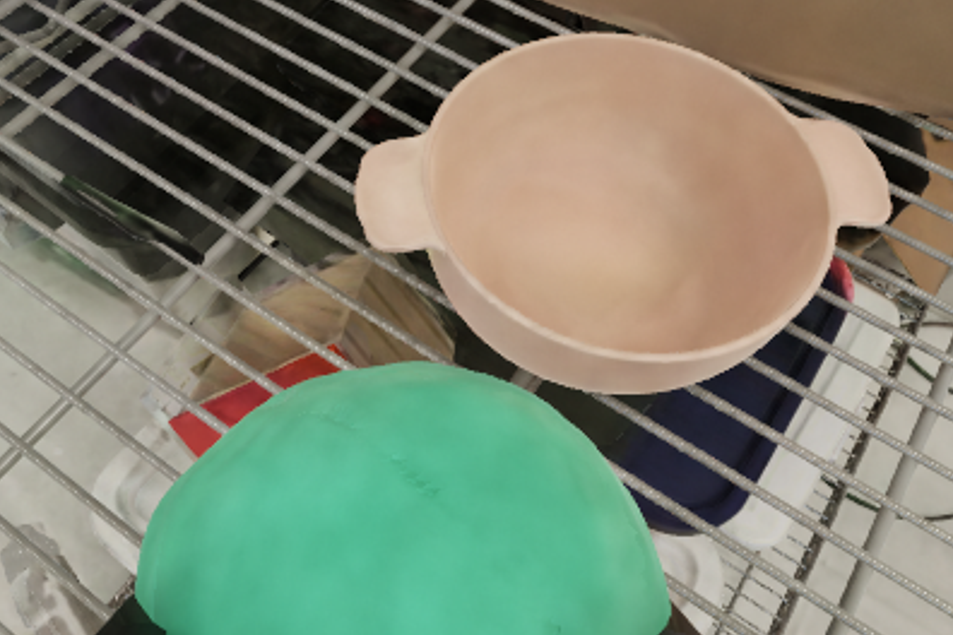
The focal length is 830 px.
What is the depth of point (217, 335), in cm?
52.3
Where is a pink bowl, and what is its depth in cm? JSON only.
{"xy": [598, 191], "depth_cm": 30.2}
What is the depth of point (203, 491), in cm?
9.4
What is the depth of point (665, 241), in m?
0.293
